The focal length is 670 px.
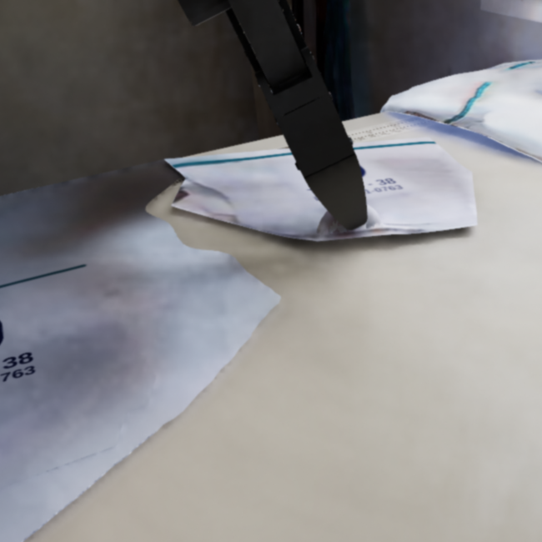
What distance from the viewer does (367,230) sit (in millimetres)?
359

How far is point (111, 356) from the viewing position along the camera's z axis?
0.29 m

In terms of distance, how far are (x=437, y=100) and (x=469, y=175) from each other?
0.15 metres

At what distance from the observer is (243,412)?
0.25m

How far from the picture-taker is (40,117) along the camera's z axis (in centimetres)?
117.2

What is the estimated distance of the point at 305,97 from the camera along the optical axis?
0.30m

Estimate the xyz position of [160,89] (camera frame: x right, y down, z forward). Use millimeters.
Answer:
(-195, -324, 1232)

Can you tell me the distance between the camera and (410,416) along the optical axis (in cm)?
24.1

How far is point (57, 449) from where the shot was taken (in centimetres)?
24.2

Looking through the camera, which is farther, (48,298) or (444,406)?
(48,298)

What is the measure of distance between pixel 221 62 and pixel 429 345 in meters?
1.07

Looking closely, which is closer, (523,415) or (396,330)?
(523,415)

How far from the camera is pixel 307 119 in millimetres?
303

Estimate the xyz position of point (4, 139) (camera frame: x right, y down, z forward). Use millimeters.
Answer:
(-442, -218, 1163)

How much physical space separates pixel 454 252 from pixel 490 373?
10.4cm

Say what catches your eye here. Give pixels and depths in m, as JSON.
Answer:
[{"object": "hanging dark teal fabric", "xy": [333, 37], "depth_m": 0.884}]

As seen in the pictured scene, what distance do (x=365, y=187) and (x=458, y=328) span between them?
164 mm
